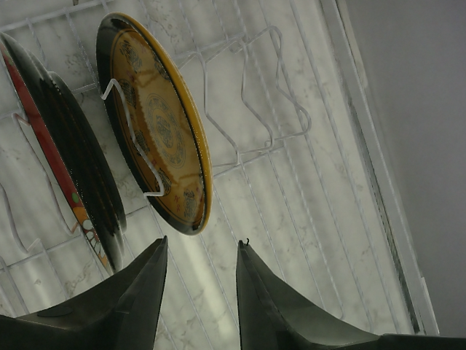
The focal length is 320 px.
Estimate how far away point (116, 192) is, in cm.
16.9
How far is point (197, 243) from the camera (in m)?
0.312
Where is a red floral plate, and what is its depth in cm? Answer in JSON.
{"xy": [92, 208], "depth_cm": 13.8}
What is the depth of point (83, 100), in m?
0.280
